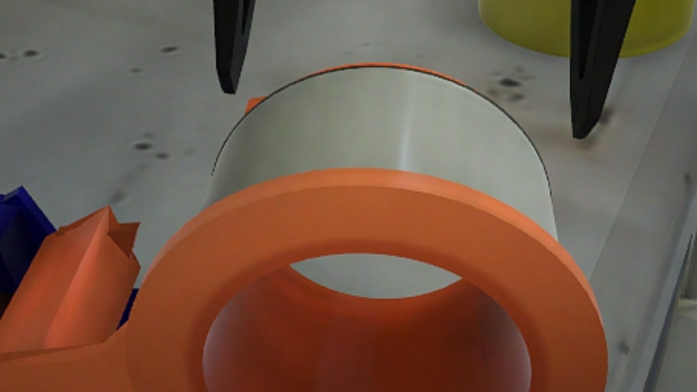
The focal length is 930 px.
Query: distance from camera to the spot at x=273, y=326? A rough figure will do. Spell it out.
Result: Twenty-two centimetres
Query: Assess if the spot at x=564, y=16 is at a larger distance from the camera than the spot at x=541, y=290.
Result: Yes
Query: How far back from the lens is the spot at x=587, y=310? A rough figure will do. Spell it out.
Result: Sixteen centimetres
Query: What is the distance between the camera and the spot at x=386, y=156? A rough figure will do. Spell it out.
Result: Seventeen centimetres
Query: If you measured straight from the spot at x=564, y=16 to the spot at x=328, y=311 with a ruler, what would you get? A rough figure will do. Spell it out.
Result: Nineteen centimetres
